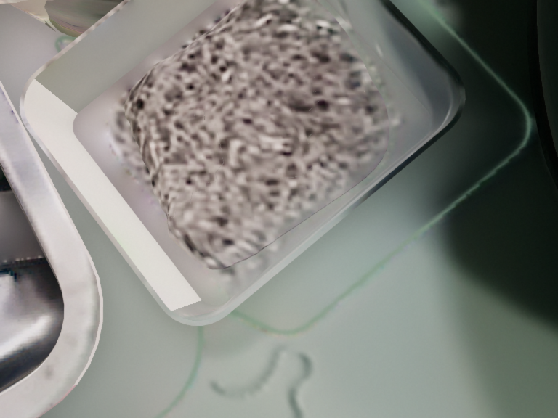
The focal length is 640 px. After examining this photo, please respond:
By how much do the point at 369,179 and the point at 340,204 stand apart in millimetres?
13

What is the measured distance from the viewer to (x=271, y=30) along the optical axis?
0.22 metres

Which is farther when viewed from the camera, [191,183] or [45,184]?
[191,183]

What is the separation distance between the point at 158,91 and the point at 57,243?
66mm

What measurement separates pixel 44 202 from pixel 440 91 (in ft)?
0.42

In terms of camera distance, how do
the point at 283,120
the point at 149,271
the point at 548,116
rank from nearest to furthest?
the point at 548,116
the point at 149,271
the point at 283,120

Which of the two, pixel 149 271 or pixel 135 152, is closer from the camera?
pixel 149 271

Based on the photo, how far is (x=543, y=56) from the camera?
6.53 inches

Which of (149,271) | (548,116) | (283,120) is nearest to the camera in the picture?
(548,116)

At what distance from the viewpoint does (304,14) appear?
8.82 inches

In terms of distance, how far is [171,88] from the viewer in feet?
0.73

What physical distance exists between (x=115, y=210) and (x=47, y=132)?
34mm

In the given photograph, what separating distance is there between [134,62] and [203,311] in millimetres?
94

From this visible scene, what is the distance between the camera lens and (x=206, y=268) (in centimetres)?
21.5

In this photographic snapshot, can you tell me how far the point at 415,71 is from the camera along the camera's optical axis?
0.686 feet

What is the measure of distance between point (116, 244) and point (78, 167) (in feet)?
0.11

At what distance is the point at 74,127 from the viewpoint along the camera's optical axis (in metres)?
0.23

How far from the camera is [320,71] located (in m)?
0.22

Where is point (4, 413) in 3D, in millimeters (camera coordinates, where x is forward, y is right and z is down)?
(179, -77, 57)

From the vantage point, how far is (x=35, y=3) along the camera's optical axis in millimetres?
211

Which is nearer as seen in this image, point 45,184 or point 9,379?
point 45,184

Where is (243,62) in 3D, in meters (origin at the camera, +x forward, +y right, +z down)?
(0.220, -0.012, -0.050)

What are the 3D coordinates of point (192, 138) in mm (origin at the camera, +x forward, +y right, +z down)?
(217, -29, -24)
